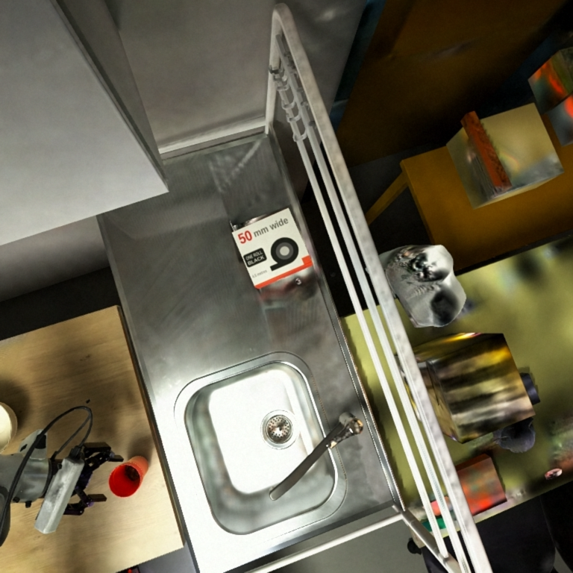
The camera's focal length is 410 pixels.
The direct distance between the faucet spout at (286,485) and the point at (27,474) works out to 54 cm.
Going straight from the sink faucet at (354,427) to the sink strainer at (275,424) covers 34 cm.
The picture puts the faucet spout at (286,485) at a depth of 96 cm.
